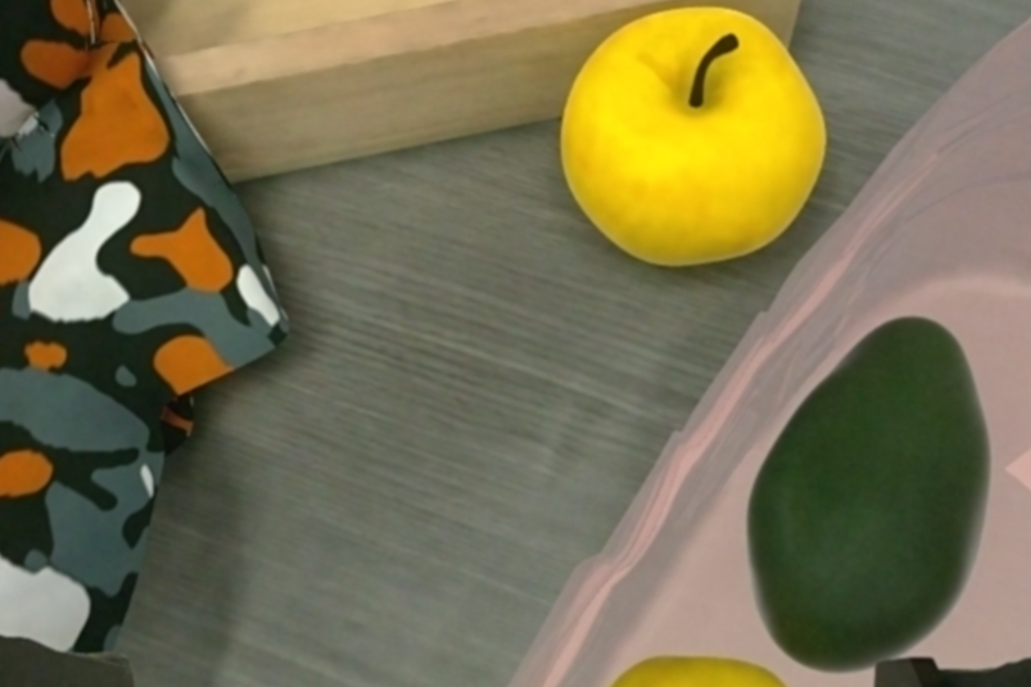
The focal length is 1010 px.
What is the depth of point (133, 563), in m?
0.255
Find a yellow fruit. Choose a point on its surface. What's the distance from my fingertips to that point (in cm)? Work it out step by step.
Where the fingertips would meet: at (500, 637), depth ≈ 10.5 cm
Yellow fruit: at (675, 133), depth ≈ 27.7 cm
Forward = object depth − fingertip depth = 27.7 − 10.5 = 17.2 cm
Right of the fingertips ≈ 3.6 cm
Down from the fingertips ≈ -8.1 cm
Straight-line distance = √(forward² + right² + down²) = √(17.2² + 3.6² + (-8.1)²) = 19.3 cm
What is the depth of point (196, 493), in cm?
31.4
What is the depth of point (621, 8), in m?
0.314
